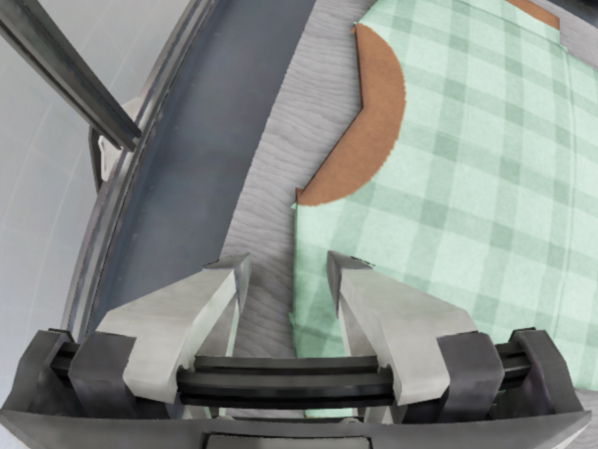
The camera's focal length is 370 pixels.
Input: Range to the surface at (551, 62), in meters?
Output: 0.206
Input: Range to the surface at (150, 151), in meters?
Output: 0.286
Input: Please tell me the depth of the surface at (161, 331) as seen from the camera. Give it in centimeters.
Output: 8.0
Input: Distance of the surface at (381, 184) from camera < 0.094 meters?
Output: No
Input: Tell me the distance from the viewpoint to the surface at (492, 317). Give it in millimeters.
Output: 168
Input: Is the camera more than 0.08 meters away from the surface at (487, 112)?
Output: Yes
